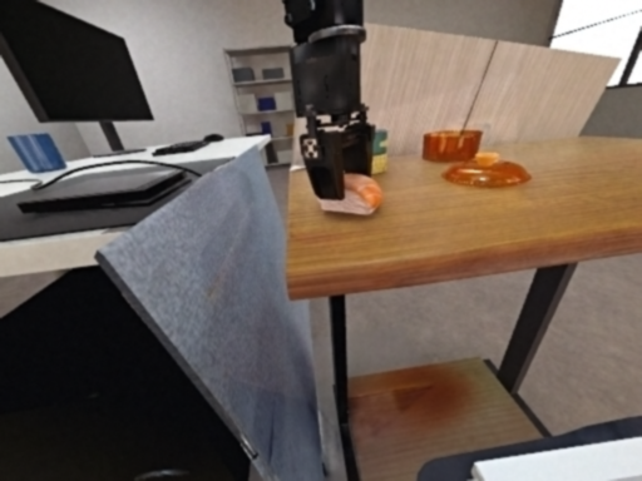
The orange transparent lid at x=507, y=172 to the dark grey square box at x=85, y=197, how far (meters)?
0.436 metres
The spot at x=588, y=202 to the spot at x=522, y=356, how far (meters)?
0.618 metres
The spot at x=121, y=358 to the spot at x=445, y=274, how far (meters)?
0.519 metres
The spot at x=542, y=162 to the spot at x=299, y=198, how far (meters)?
0.335 metres
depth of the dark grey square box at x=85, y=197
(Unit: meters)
0.246 metres
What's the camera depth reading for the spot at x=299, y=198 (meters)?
0.275 metres
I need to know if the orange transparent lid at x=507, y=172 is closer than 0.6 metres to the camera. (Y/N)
Y
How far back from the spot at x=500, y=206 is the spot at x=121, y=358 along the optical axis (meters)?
0.197 metres
